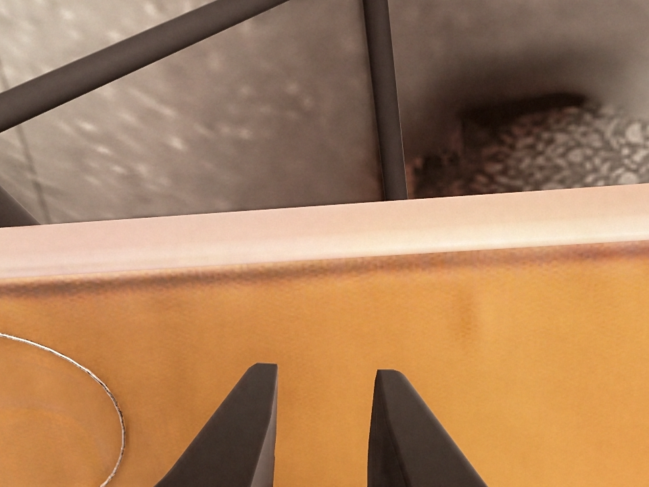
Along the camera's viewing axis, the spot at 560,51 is 728 mm out.
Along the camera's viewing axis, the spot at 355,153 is 787 mm out.
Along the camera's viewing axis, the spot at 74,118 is 793 mm out.
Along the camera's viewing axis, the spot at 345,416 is 174 mm out.
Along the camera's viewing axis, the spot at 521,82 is 743 mm out.
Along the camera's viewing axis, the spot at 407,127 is 771 mm out.
